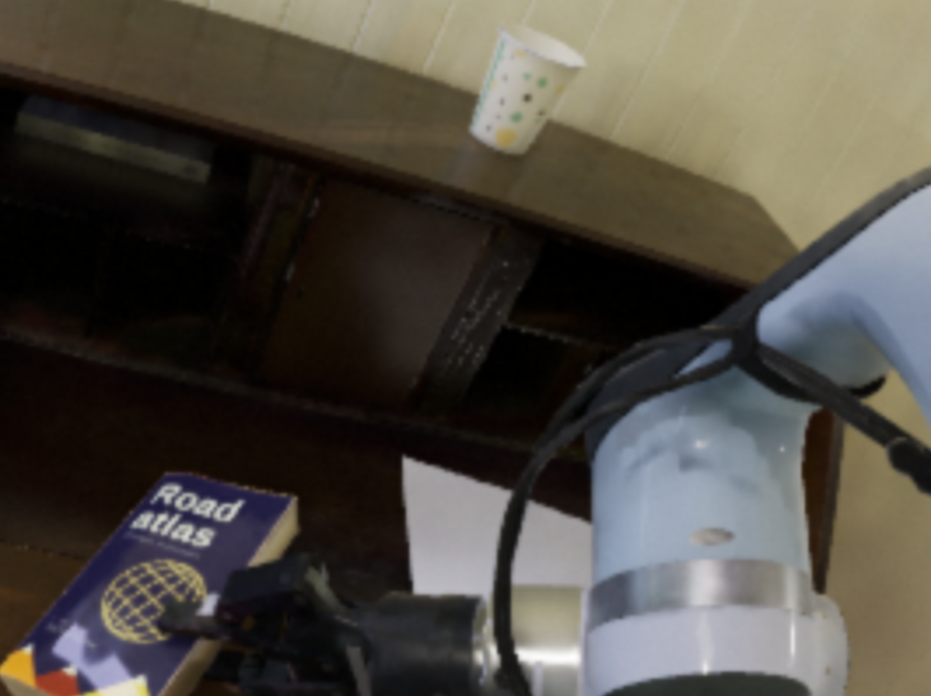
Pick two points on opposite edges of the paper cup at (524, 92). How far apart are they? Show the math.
Real span ≈ 6.8 cm
Edges: (486, 80), (555, 103)
Span in the image = √((555 − 486)² + (103 − 80)²) = 73 px
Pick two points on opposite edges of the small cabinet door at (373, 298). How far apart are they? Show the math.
Real span ≈ 15.1 cm
Edges: (290, 269), (443, 323)
Span in the image = √((443 − 290)² + (323 − 269)²) = 162 px
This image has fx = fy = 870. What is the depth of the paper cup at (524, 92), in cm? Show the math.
Depth = focal length × real span / span in the image = 870 × 6.8 / 73 = 81.0 cm
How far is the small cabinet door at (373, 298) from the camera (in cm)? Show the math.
Depth = focal length × real span / span in the image = 870 × 15.1 / 162 = 81.1 cm
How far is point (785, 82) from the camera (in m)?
1.04
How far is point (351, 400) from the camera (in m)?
0.85
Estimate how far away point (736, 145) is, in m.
1.08
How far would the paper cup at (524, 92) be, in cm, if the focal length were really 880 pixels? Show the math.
Depth = focal length × real span / span in the image = 880 × 6.8 / 73 = 82.0 cm
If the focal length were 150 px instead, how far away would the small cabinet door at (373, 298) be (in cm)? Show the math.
Depth = focal length × real span / span in the image = 150 × 15.1 / 162 = 14.0 cm
